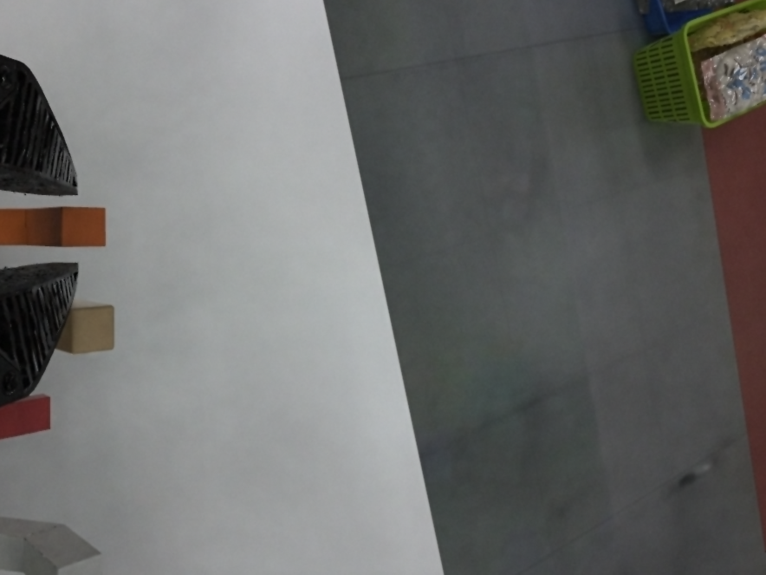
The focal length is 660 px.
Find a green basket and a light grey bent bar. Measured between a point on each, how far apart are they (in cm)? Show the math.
Green basket: at (701, 73), depth ≈ 162.8 cm
Light grey bent bar: at (36, 552), depth ≈ 20.6 cm
Gap in the image plane ≈ 115.3 cm
Depth gap = 162.8 - 20.6 = 142.2 cm
Total distance = √(gap in the image plane² + depth gap²) = √(115.3² + 142.2²) = 183.1 cm
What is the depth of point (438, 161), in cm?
142.5
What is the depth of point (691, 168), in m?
1.787
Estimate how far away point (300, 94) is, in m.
0.431
